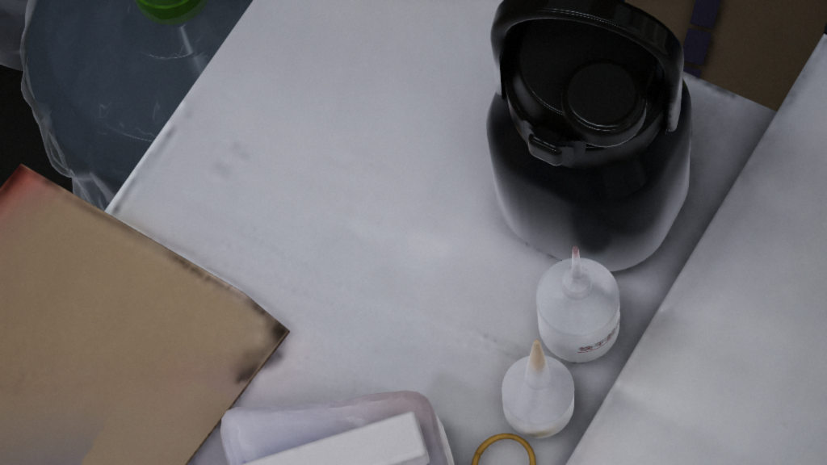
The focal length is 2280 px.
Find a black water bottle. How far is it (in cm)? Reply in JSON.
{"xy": [569, 214], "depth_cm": 123.8}
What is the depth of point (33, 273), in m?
1.335
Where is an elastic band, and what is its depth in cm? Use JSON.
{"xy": [514, 437], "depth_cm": 128.0}
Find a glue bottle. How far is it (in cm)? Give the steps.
Pixel: (551, 407)
Edge pixels: (509, 368), (566, 423)
Apparent size = sqrt((566 - 509)**2 + (423 - 368)**2) = 79 px
True size ~ 4.6 cm
Distance from the camera = focal length * true size / apparent size = 2280 * 4.6 / 79 = 132.8 cm
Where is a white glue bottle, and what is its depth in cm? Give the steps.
Pixel: (560, 326)
Edge pixels: (537, 312), (620, 307)
Apparent size = sqrt((620 - 537)**2 + (312 - 307)**2) = 83 px
True size ~ 4.6 cm
Distance from the camera = focal length * true size / apparent size = 2280 * 4.6 / 83 = 126.4 cm
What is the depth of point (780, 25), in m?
2.053
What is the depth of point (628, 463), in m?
1.257
